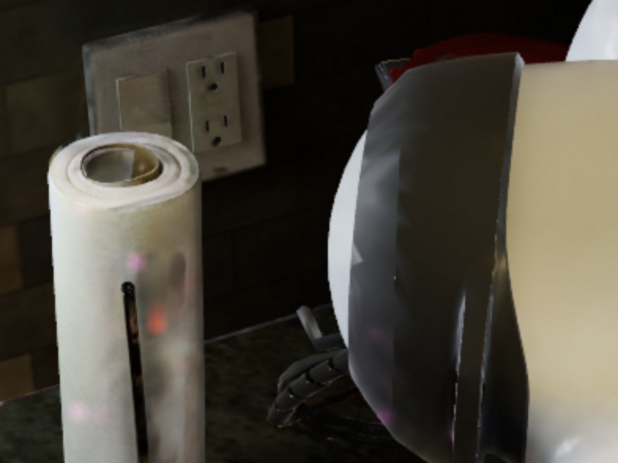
- Which is the more distant of point x=213, y=240 and point x=402, y=155? Reply in plain English.
- Point x=213, y=240 is more distant.
- Which one is deeper in the image, point x=446, y=211 or point x=172, y=317? Reply in plain English.
- The more distant is point x=172, y=317.
- camera to point x=84, y=219 distance pls
Reply in plain English.
- I'd estimate 1144 mm.
